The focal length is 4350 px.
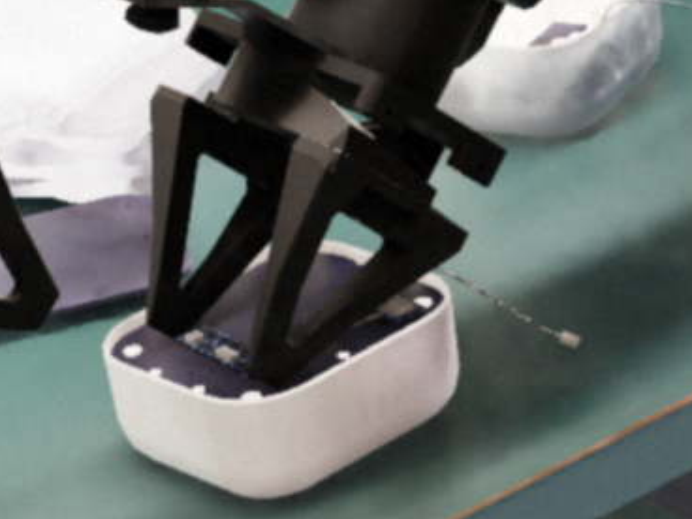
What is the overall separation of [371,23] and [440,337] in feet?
0.356

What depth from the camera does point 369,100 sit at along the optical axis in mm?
1360

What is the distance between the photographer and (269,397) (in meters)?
1.382

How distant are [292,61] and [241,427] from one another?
118mm

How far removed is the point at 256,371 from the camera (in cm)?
138.6

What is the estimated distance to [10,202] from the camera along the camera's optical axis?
1283mm

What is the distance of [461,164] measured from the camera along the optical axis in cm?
138.8

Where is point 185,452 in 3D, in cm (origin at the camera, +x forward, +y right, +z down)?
(141.1, -5.2, 6.3)

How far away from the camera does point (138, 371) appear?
1.413m

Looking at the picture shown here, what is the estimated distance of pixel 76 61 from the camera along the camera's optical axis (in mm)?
1634

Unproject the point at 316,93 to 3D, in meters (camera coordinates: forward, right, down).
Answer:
(1.380, -0.009, -0.053)

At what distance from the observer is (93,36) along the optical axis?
5.418 ft
